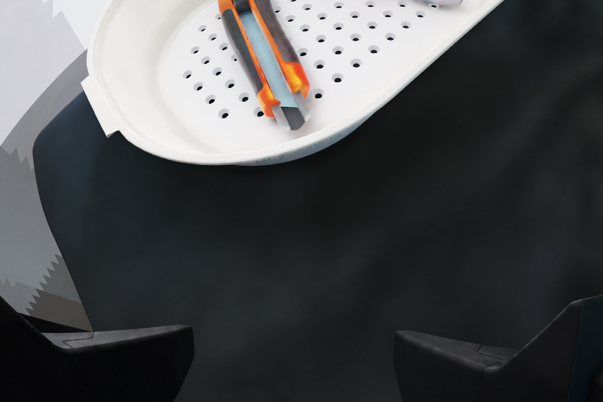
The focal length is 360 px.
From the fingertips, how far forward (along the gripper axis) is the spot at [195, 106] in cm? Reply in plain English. Still 10.9 cm.
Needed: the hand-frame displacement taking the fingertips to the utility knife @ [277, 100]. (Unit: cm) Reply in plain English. You'd move 1.5 cm left, 9.9 cm up and 8.4 cm forward.
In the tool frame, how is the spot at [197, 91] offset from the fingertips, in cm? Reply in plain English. The TCP reaches the spot at [197, 91] after a tool-frame translation of 7.2 cm left, 11.6 cm up and 11.3 cm forward.
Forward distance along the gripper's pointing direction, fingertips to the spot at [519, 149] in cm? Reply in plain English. The spot at [519, 149]: 7.8 cm.
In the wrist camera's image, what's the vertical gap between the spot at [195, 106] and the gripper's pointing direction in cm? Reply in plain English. Target offset 10.4 cm up.
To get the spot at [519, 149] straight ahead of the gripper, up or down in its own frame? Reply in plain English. In the gripper's own frame, the vertical direction toward the spot at [519, 149] is up.
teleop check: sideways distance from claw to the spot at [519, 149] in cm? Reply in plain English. Around 11.8 cm right.
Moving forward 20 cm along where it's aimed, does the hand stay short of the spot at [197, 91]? no
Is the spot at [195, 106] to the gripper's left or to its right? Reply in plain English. For the spot at [195, 106], it's left.
